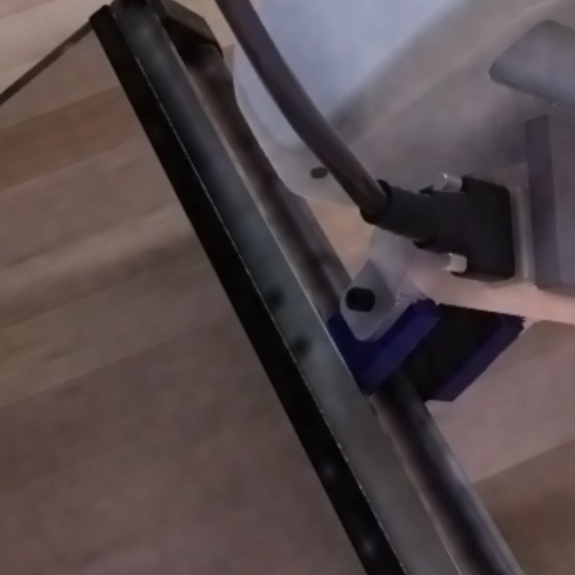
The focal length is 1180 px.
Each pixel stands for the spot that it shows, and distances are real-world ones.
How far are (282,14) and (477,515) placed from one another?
14.0 cm

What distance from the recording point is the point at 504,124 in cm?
24.5

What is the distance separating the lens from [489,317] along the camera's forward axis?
0.328m

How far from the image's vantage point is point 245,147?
0.383m

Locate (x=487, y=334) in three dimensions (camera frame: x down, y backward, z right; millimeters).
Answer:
(13, -327, 55)

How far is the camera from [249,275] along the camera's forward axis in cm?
33.4

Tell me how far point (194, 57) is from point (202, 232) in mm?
89

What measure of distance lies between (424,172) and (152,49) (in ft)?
0.554

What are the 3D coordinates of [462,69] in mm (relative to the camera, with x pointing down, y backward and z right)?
(-41, -226, 33)

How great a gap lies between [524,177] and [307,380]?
0.098 metres

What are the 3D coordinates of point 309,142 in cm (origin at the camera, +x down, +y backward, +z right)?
(-2.4, -20.1, 0.4)

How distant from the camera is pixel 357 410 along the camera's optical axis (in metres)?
0.302

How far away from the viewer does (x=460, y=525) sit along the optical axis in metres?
0.301

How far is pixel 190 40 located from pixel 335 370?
0.153 m

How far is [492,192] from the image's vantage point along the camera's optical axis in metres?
0.228

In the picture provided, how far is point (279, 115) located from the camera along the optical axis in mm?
230

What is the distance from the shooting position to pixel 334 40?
8.78 inches
